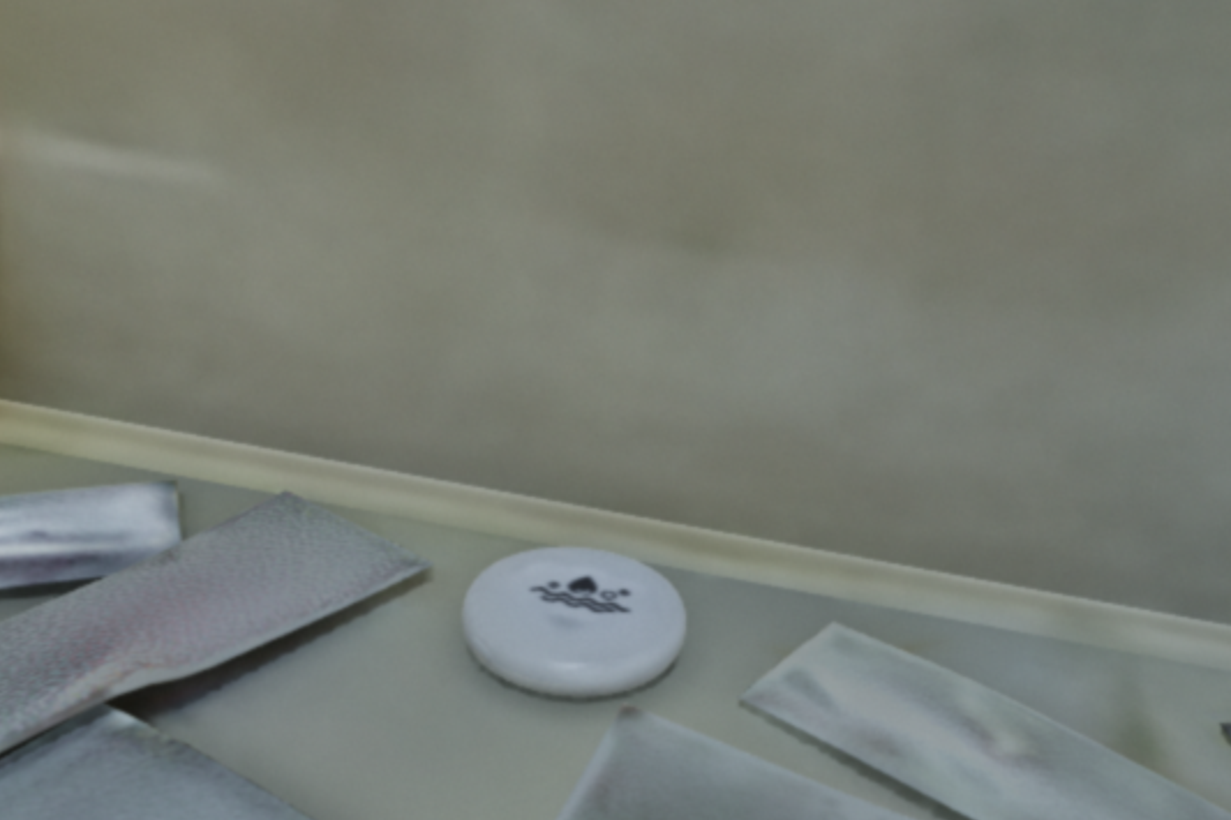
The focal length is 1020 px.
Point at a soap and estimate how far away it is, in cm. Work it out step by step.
Position in the image: (527, 601)
Opposite edges: (461, 622), (685, 622)
Size in the image = 685 - 461 = 224 px
Actual size ≈ 4.2 cm
Distance = focal length · actual size / size in the image = 1020 · 4.2 / 224 = 19.1 cm
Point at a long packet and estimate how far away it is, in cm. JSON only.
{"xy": [292, 560], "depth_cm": 19.8}
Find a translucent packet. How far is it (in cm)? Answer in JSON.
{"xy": [883, 694], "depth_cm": 18.9}
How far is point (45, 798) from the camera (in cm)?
13.7
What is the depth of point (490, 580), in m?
0.199
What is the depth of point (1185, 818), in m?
0.171
